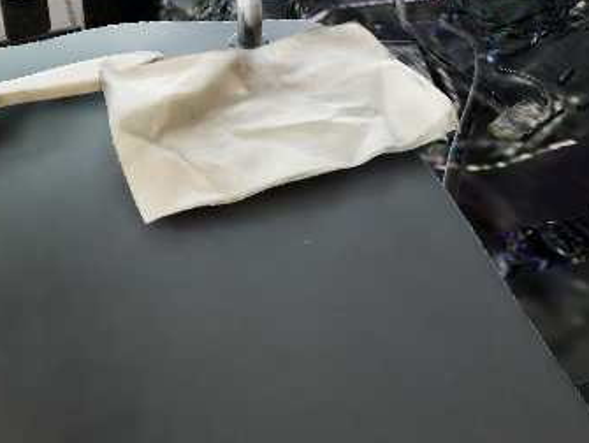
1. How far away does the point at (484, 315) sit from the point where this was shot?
38.4 cm
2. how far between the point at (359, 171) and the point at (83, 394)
17.4 cm
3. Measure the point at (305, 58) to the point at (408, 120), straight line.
7.9 cm
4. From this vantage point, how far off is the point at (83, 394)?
34.6 cm
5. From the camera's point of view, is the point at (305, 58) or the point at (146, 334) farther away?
The point at (305, 58)
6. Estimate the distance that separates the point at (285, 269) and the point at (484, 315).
8.3 cm
